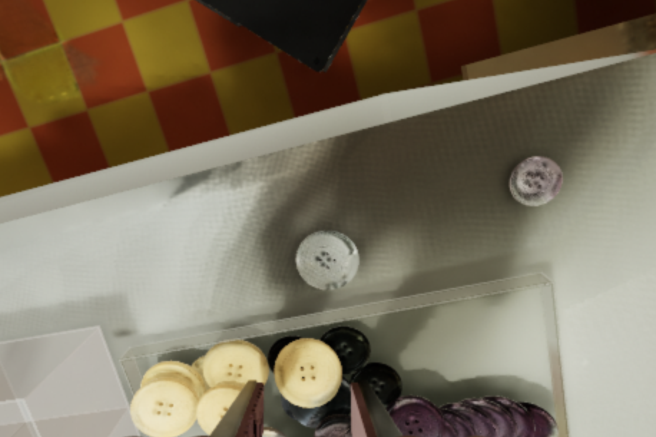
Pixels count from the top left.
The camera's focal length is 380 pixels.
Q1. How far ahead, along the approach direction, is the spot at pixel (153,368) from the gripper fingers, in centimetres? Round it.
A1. Estimated 1 cm.

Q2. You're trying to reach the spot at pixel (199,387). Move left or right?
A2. Pretty sure it's left.

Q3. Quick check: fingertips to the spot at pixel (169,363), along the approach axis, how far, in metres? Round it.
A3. Approximately 0.01 m.

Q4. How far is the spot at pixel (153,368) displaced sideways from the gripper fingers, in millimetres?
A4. Estimate: 69 mm left.

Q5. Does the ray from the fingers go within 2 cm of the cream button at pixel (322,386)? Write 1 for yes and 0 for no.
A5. 1

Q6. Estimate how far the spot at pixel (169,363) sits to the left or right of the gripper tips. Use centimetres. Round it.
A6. About 6 cm left.

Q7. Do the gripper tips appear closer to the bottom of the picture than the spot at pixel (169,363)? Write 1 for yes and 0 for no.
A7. 1.

